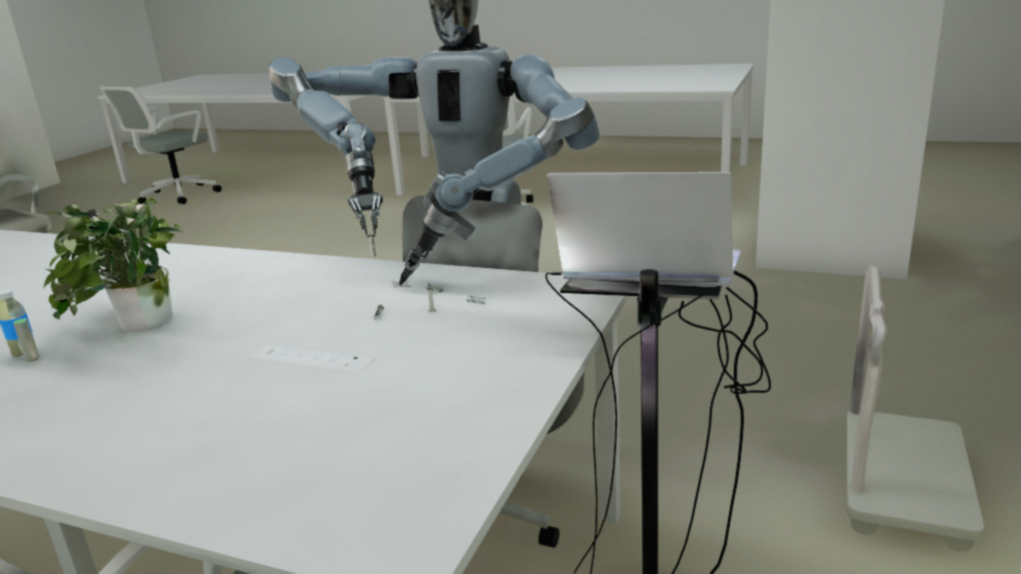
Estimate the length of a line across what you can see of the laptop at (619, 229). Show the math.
True size ~ 36.3 cm
Opposite edges: (555, 229), (732, 229)
Size in the image = 732 - 555 = 177 px
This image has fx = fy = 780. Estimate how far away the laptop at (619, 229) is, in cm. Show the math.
Distance from the camera = focal length * true size / size in the image = 780 * 36.3 / 177 = 160.0 cm
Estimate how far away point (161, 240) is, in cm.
198.2
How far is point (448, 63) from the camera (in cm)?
224.2
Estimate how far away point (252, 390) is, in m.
1.646
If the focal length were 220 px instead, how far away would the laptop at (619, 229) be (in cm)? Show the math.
Distance from the camera = focal length * true size / size in the image = 220 * 36.3 / 177 = 45.1 cm
